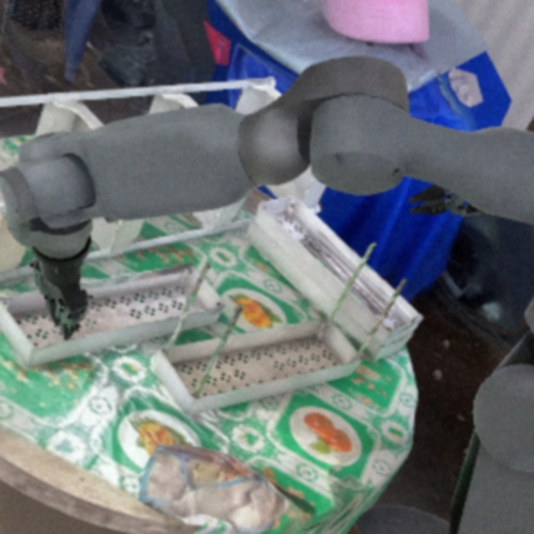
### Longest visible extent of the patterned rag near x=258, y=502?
About 0.20 metres, I think.

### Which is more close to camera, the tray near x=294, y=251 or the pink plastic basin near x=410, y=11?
The tray.

